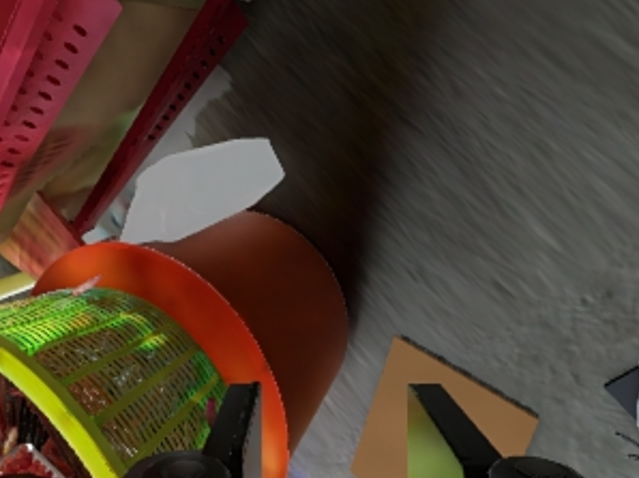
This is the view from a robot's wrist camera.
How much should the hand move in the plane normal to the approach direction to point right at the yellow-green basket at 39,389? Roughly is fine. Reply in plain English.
The in-plane displacement from the gripper axis to the yellow-green basket at 39,389 amounts to 18 centimeters left and 7 centimeters down.
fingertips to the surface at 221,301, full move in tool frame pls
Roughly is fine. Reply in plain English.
Measured from the fingertips in the end effector's frame, the surface at 221,301 lies 8 centimeters left, 4 centimeters down and 40 centimeters forward.
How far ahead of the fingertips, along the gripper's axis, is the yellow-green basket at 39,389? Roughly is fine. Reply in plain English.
For the fingertips to be even with the yellow-green basket at 39,389, the arm must advance 24 centimeters.
